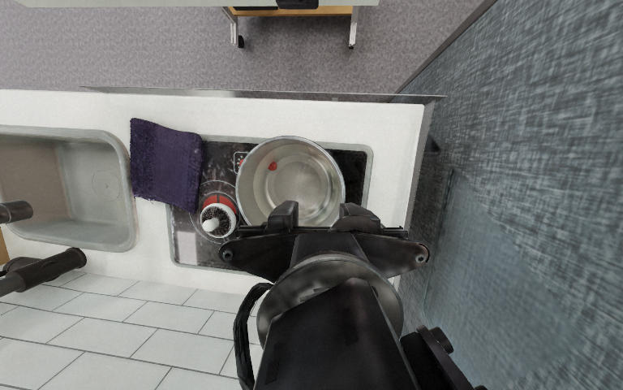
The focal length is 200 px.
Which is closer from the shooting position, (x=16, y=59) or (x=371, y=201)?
(x=371, y=201)

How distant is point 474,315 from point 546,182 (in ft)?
0.529

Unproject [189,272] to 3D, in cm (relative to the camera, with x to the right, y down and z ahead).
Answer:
(-18.8, 11.9, 31.1)

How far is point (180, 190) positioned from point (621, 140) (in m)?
0.393

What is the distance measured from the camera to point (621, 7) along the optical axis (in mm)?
128

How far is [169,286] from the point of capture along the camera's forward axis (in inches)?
12.47

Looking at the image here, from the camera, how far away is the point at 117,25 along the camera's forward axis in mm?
870

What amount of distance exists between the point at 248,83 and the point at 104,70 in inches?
27.02

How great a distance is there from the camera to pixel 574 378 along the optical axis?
0.136 metres

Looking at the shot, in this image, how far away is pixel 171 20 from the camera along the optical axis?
0.839 m

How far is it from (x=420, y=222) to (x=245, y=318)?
38.9 centimetres

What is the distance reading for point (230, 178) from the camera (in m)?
0.266

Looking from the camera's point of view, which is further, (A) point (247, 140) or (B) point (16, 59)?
(B) point (16, 59)

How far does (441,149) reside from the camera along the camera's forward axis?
33.4 centimetres

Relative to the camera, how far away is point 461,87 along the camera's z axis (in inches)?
11.58

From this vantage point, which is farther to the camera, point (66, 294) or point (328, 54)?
point (328, 54)

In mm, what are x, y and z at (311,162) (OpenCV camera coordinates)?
(1, -39, 249)
